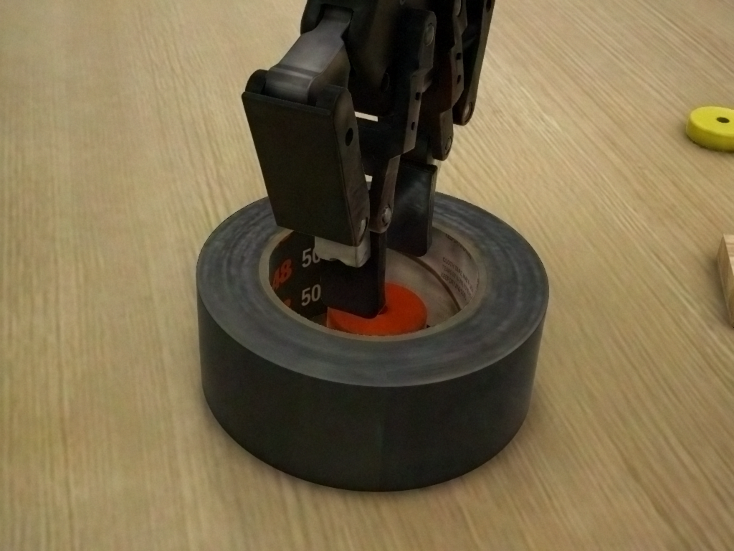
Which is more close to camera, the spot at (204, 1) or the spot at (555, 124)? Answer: the spot at (555, 124)
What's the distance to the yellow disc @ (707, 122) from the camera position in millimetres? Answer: 560 mm
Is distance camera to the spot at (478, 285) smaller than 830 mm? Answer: yep
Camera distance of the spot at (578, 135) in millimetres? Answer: 563 mm
